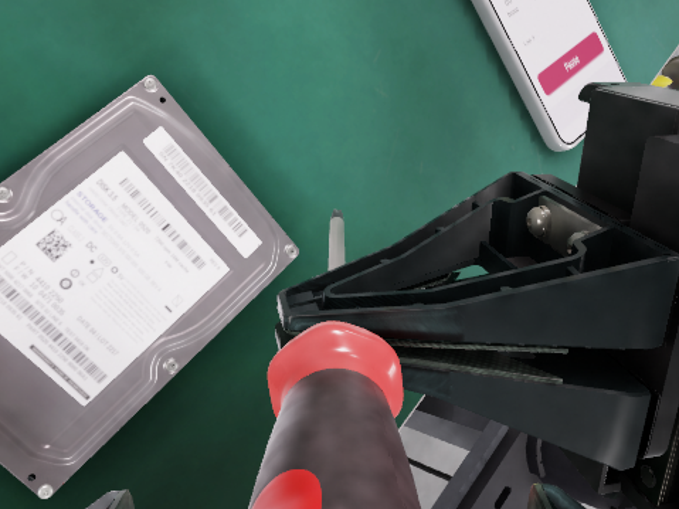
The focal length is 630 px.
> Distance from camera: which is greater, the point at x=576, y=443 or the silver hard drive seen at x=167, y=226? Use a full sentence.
When the point at x=576, y=443 and the silver hard drive seen at x=167, y=226 are compared by camera distance, the farther is the silver hard drive seen at x=167, y=226.
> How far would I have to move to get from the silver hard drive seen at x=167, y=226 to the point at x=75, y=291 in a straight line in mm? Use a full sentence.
Taking depth into account, the silver hard drive seen at x=167, y=226 and the point at x=75, y=291 are 45 millimetres apart.
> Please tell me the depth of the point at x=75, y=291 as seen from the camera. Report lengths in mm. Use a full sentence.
The distance between the camera and the point at x=75, y=291 comes out to 252 millimetres.
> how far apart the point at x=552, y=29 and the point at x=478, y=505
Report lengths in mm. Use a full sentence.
A straight line from the point at x=552, y=29 to the point at x=478, y=505 would be 288 millimetres long.
